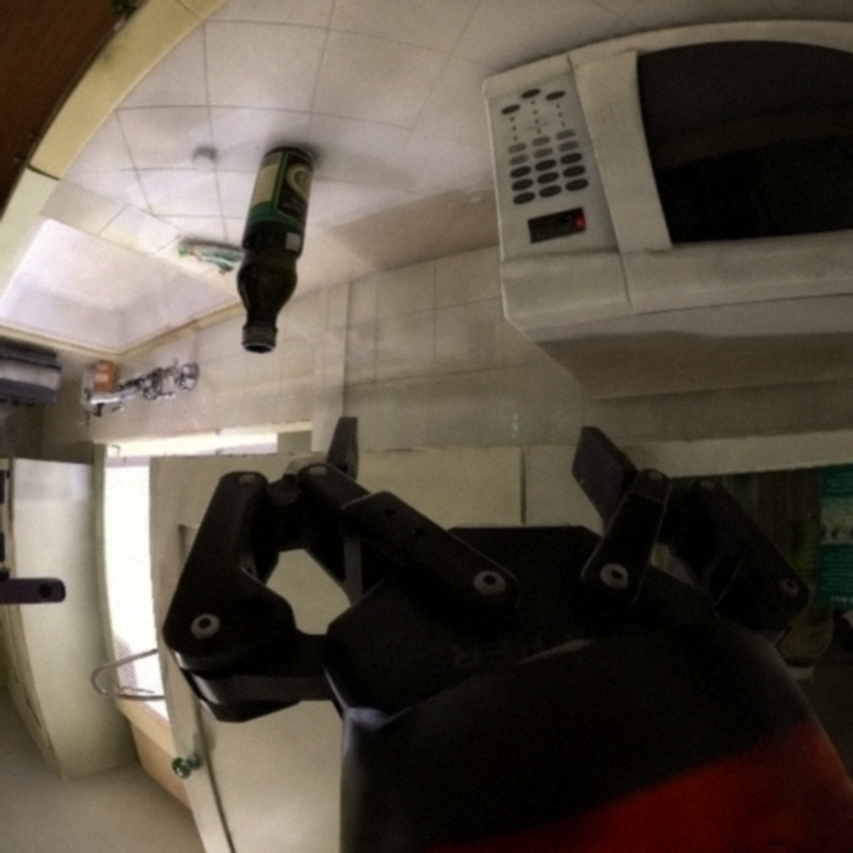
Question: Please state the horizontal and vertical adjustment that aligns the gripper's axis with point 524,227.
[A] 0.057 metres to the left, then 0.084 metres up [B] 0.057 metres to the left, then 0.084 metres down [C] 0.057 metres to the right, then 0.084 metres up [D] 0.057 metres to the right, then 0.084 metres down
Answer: C

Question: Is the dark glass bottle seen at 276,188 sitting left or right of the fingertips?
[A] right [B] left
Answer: B

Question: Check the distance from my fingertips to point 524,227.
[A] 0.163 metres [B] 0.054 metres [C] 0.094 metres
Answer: A

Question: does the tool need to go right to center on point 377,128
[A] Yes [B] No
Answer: B

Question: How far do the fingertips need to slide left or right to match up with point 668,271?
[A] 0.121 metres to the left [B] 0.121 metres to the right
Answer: B

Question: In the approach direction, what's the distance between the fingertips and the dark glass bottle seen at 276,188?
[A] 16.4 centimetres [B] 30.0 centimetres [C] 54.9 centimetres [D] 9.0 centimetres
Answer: B

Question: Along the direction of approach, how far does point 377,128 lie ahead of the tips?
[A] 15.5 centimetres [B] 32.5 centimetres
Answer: B

